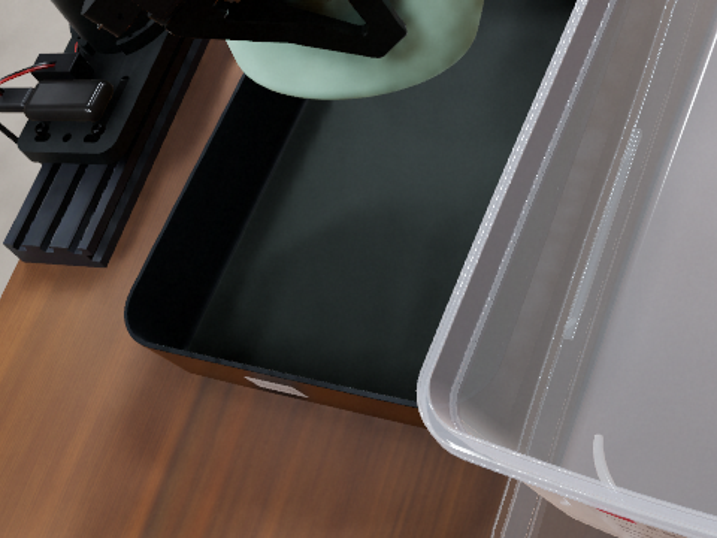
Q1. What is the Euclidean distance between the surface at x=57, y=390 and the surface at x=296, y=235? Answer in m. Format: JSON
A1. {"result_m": 0.144}

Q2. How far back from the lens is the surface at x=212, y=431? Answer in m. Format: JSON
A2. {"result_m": 0.511}

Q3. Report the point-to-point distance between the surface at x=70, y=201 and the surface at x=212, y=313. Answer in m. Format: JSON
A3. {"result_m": 0.125}

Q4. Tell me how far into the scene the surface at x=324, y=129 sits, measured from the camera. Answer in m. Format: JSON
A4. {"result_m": 0.581}

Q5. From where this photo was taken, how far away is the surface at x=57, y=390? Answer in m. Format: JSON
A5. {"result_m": 0.560}

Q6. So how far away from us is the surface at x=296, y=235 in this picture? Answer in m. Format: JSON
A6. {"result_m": 0.549}

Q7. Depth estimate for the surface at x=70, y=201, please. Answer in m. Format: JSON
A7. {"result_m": 0.612}

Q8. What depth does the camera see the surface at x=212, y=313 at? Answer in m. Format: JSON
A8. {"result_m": 0.543}

